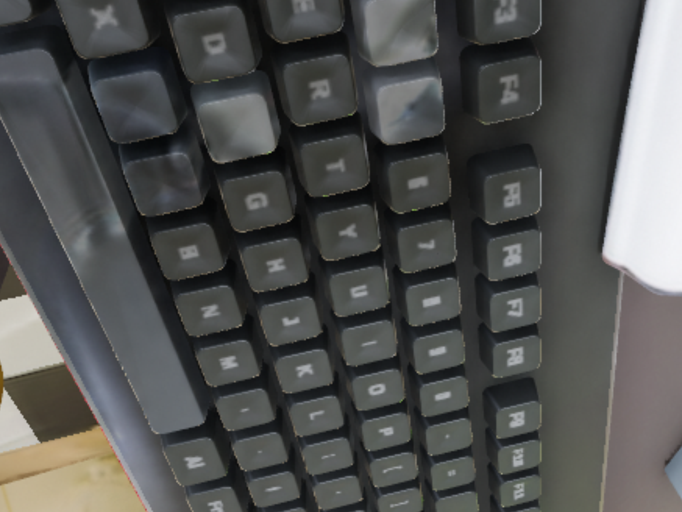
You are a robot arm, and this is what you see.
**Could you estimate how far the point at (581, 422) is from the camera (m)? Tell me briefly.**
Close to 0.253 meters.

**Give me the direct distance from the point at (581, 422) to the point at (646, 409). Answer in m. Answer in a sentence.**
I'd say 0.053 meters.

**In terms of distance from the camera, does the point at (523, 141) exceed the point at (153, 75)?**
yes

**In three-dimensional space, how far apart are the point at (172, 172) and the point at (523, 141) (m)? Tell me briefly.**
Roughly 0.087 meters.

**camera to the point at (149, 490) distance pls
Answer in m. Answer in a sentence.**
It's about 0.243 meters away.

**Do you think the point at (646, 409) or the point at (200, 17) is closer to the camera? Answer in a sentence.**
Pretty sure it's the point at (200, 17).

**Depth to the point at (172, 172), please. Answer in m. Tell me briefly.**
Around 0.163 meters.

